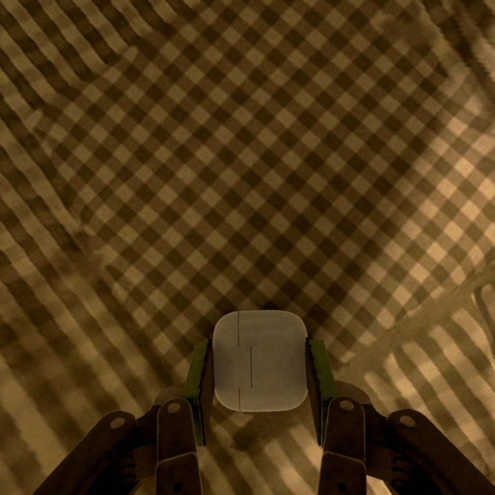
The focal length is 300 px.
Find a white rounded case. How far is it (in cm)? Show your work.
Location: (255, 374)
Opposite edges: (259, 310), (260, 411)
Size in the image = √((260 − 259)² + (411 − 310)²) = 101 px
True size ≈ 4.8 cm
Depth = focal length × true size ÷ size in the image = 300 × 4.8 ÷ 101 = 14.3 cm
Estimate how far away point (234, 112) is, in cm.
19.0
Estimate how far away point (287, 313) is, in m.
0.155
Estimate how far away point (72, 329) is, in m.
0.175
